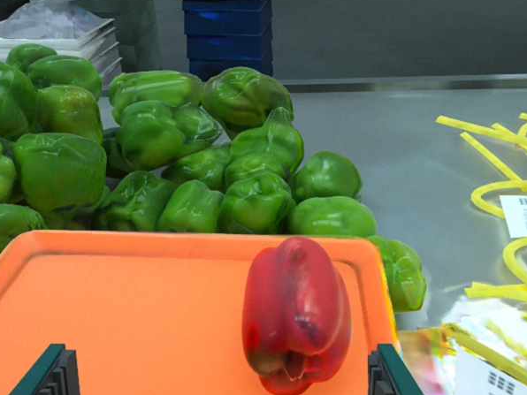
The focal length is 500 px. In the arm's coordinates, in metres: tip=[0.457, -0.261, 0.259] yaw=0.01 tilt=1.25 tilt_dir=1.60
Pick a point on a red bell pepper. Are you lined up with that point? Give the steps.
Red bell pepper: at (316, 307)
Where the gripper would land if lowered vertically: below the picture
Offset right in the picture ≈ 0.041 m
Offset up in the picture ≈ 0.097 m
Picture right, in the arm's axes = (cos(yaw), sin(yaw)) = (cos(0.01), sin(0.01)) = (1.000, 0.010)
Picture up, in the arm's axes = (-sin(yaw), cos(yaw)) = (-0.010, 1.000)
Move = offset right × picture right + offset up × picture up = 0.041 × (1.000, 0.010) + 0.097 × (-0.010, 1.000) = (0.040, 0.097) m
Target = tip + move = (0.457, -0.261) + (0.040, 0.097) = (0.497, -0.164) m
Length of the move = √(0.040² + 0.097²) = 0.105 m
Lined up (within 0.02 m)? 0.105 ≥ 0.02, so no
